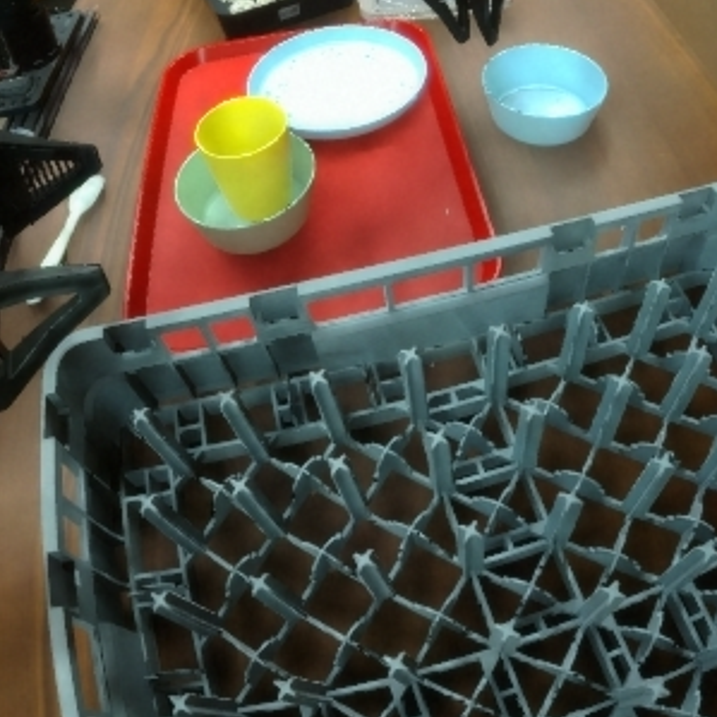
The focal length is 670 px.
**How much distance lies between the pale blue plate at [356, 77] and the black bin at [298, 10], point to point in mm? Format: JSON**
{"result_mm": 151}

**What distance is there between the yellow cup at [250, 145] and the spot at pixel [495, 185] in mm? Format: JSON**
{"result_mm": 218}

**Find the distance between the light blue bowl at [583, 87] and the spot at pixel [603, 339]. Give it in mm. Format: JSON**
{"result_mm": 293}

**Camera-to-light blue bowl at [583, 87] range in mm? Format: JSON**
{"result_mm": 594}

